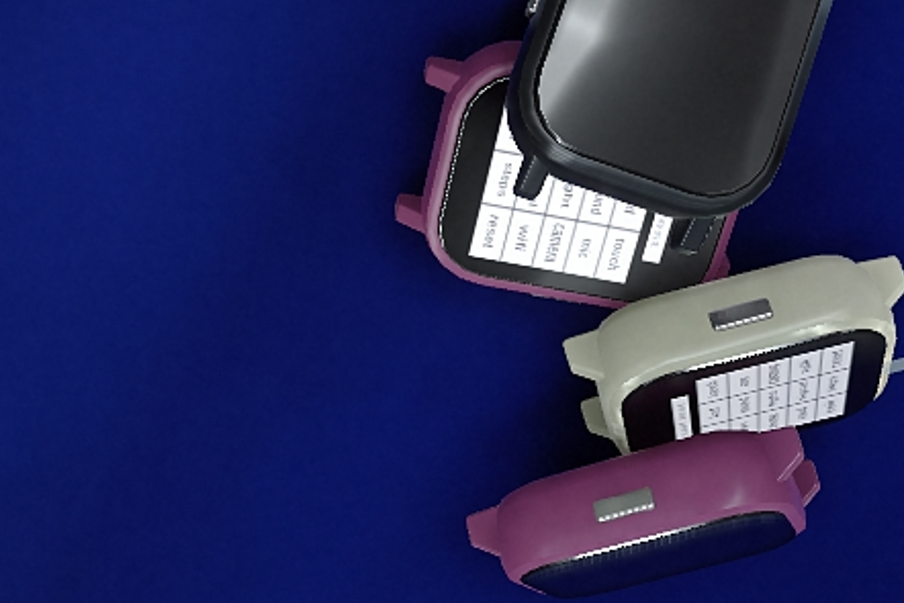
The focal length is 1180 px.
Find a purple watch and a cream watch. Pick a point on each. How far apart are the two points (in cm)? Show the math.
Purple watch: pixel (596, 505), depth ≈ 19.1 cm
Cream watch: pixel (837, 364), depth ≈ 18.8 cm
Gap in the image plane ≈ 4.5 cm
Depth gap = 19.1 - 18.8 = 0.3 cm
Total distance = √(gap in the image plane² + depth gap²) = √(4.5² + 0.3²) = 4.5 cm
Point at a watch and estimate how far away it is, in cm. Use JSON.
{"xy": [626, 15], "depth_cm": 16.8}
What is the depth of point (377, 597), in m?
0.24
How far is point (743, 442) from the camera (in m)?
0.19
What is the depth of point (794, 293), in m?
0.18
